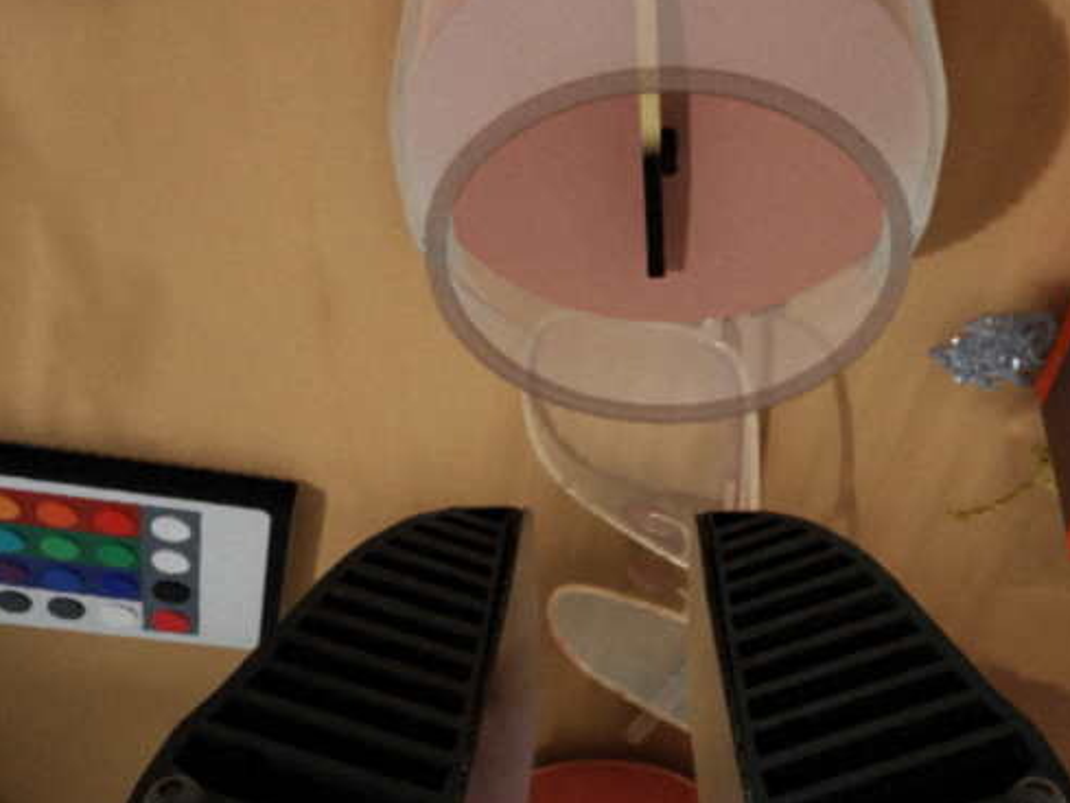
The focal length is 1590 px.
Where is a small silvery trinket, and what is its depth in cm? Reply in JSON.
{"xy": [992, 344], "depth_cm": 26.8}
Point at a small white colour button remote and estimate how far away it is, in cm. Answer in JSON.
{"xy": [38, 543], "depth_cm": 30.8}
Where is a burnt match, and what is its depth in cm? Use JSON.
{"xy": [655, 198], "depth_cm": 19.6}
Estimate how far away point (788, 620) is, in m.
0.126
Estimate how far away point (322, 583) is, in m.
0.130
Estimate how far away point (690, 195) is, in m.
0.202
